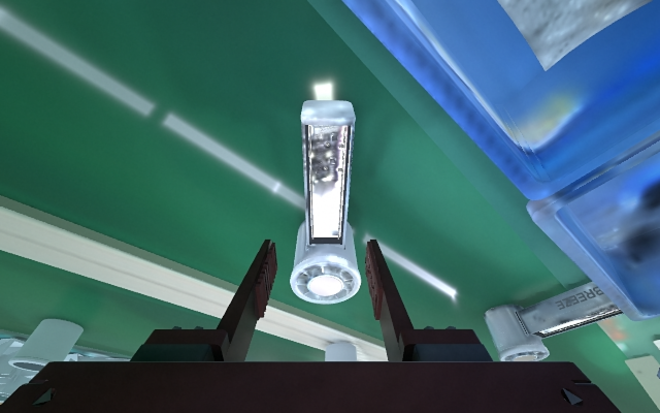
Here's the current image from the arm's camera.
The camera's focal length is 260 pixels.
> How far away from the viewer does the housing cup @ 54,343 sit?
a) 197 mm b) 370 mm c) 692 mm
b)
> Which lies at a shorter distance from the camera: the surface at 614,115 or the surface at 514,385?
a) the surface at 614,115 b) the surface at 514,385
b)
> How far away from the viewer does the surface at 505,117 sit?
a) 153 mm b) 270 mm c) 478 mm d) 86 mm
a)
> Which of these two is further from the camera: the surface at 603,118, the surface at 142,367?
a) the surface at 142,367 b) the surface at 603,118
b)
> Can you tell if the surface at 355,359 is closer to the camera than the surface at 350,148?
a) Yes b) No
b)
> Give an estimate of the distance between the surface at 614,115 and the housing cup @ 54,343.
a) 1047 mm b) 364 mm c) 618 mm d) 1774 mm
c)
